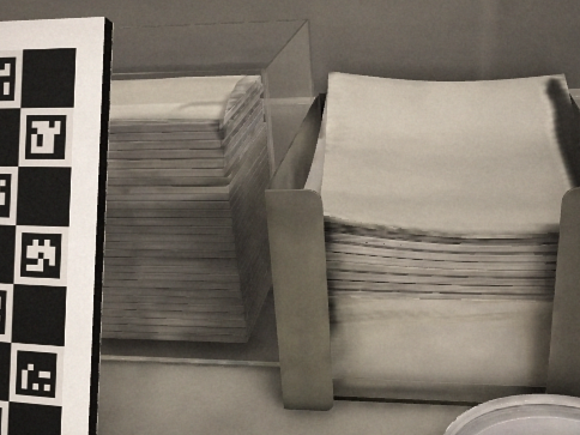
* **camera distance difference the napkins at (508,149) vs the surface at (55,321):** 0.121 m
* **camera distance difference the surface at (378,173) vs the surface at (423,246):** 0.052 m
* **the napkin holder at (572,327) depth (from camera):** 0.315 m
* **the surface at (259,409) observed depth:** 0.358 m
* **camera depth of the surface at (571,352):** 0.320 m
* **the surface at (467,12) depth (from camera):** 0.451 m
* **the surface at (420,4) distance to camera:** 0.453 m
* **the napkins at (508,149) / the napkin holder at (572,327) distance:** 0.103 m
